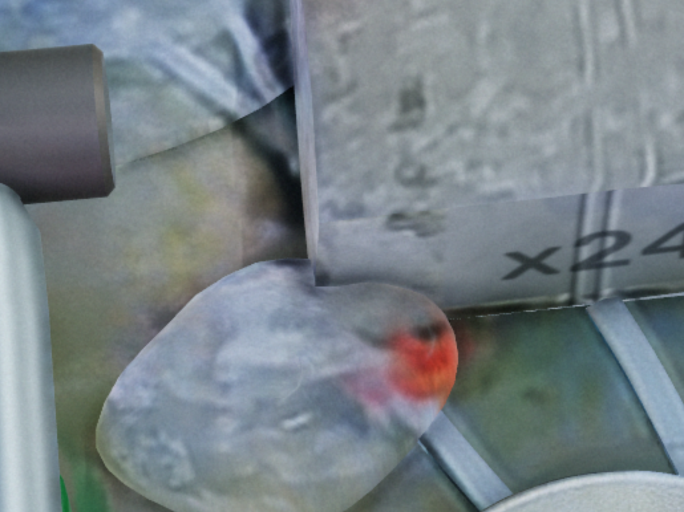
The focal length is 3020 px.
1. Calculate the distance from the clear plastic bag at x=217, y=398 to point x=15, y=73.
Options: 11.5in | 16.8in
11.5in
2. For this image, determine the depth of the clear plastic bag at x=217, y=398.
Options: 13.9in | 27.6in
27.6in
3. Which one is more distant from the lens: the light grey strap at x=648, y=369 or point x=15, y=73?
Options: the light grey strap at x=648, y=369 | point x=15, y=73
the light grey strap at x=648, y=369
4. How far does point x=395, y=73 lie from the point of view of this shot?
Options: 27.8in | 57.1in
27.8in
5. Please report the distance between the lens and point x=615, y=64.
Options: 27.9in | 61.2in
27.9in
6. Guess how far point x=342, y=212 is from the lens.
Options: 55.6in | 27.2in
27.2in
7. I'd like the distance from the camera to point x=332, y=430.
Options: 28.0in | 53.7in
28.0in
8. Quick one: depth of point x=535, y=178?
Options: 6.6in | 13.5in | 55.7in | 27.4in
27.4in
